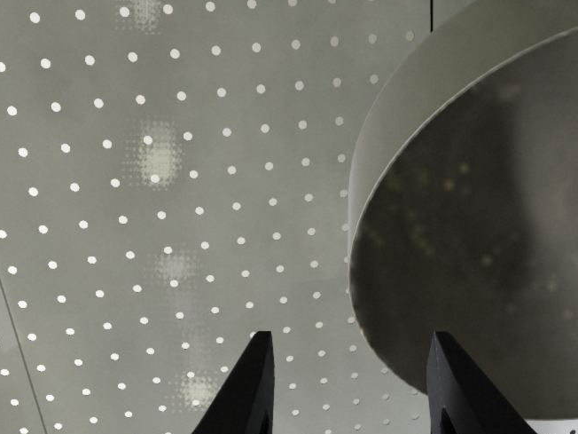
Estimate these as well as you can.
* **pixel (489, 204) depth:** 18.5 centimetres
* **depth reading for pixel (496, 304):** 19.3 centimetres
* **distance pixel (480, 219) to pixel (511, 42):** 9.5 centimetres
